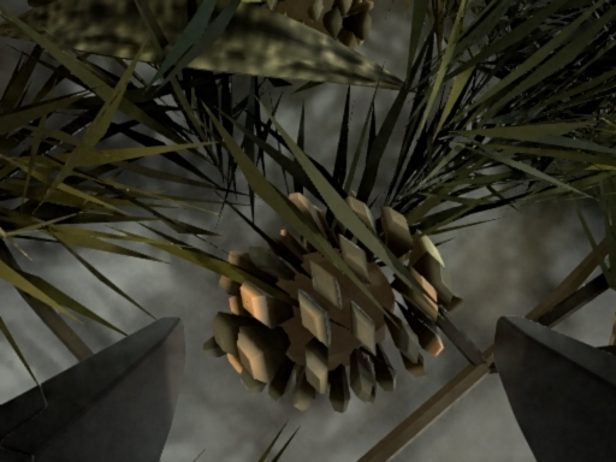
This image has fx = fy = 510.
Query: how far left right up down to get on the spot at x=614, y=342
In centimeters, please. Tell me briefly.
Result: 6.6 centimeters to the right and 0.7 centimeters down.
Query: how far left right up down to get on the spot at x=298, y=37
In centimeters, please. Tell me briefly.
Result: 0.8 centimeters to the left and 6.1 centimeters up.
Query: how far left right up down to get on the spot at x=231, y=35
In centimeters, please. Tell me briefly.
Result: 2.3 centimeters to the left and 6.2 centimeters up.
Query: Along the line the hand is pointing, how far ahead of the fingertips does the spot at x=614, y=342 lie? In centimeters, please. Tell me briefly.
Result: Roughly 1.0 centimeters.
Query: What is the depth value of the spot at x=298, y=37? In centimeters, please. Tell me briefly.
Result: Depth: 11.5 centimeters.
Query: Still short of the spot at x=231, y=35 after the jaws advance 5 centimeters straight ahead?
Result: No.
